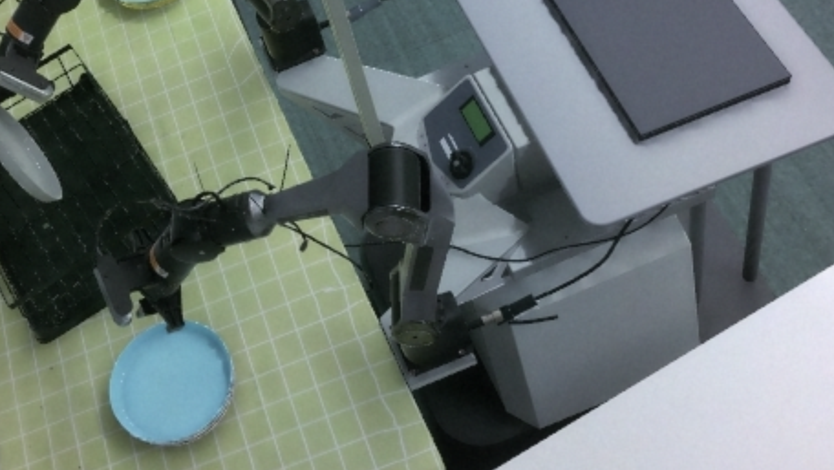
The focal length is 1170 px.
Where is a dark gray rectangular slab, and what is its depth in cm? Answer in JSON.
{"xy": [675, 64], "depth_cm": 170.1}
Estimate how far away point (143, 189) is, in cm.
189.7
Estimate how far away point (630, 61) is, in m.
1.72
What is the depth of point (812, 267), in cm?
233.7
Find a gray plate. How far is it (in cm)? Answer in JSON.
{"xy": [22, 156], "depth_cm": 178.7}
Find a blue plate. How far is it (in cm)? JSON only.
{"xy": [147, 395], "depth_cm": 168.0}
